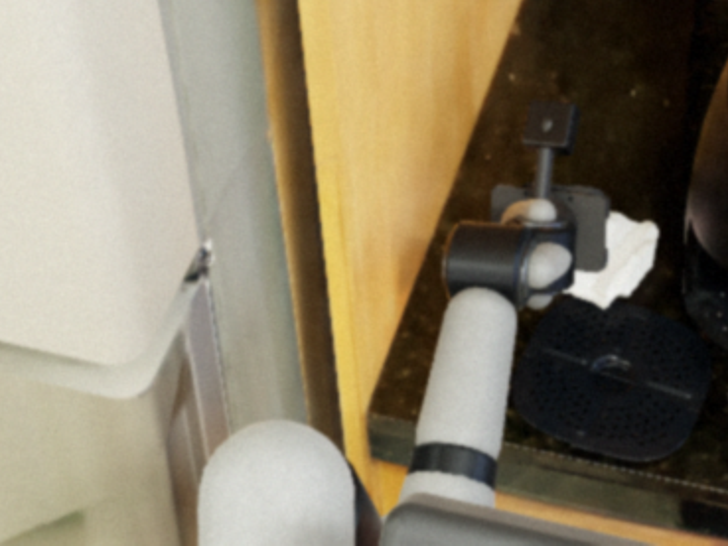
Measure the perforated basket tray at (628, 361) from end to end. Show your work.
Actual span ≈ 16.1 cm
Edges: (526, 344), (700, 413)
Span in the image = √((700 - 526)² + (413 - 344)²) = 187 px
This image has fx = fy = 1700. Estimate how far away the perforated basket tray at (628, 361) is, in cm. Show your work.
Distance from the camera = focal length · actual span / span in the image = 1700 · 16.1 / 187 = 146.4 cm
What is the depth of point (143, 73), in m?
1.022
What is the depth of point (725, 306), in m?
1.482
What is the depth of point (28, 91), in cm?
93.9
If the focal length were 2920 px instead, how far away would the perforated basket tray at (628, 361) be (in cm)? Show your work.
Distance from the camera = focal length · actual span / span in the image = 2920 · 16.1 / 187 = 251.4 cm
